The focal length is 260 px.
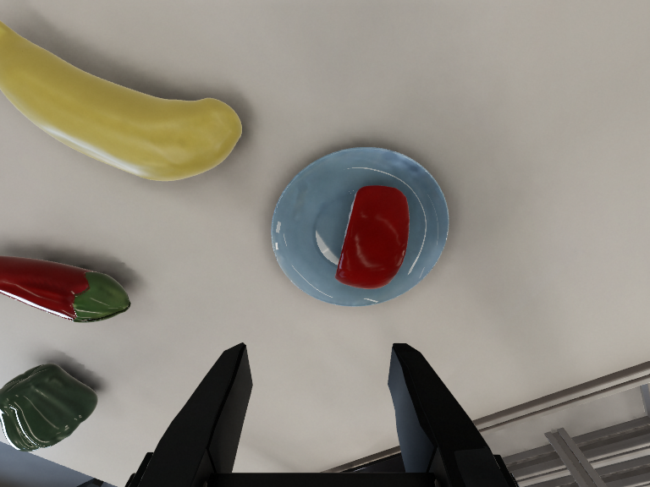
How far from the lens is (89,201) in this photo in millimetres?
138

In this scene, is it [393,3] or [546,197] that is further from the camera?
[546,197]

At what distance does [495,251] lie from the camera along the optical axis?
15.4cm

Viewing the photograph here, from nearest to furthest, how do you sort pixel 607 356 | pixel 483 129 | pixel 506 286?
1. pixel 483 129
2. pixel 506 286
3. pixel 607 356

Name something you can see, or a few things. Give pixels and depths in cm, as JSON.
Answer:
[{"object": "yellow banana", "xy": [56, 96], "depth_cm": 8.9}, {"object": "red chili pepper", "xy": [107, 300], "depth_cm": 14.3}, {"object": "green bell pepper", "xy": [57, 413], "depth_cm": 18.1}]

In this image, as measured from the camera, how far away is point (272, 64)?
0.110m

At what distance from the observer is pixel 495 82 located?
113 mm

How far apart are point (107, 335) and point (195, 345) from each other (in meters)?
0.061

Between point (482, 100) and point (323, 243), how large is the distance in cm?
10.1

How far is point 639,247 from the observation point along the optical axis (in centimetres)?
15.4

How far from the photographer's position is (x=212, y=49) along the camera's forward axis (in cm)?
10.7

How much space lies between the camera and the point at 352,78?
11.2 cm

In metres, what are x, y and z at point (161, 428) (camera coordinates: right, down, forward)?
(-0.154, 0.173, 0.244)

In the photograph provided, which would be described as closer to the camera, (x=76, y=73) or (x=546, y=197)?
(x=76, y=73)

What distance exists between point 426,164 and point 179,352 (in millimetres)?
210

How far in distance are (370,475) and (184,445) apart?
48 mm

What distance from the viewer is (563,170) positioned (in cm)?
13.2

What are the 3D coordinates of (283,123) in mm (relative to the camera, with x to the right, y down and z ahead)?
(-19, -56, 120)
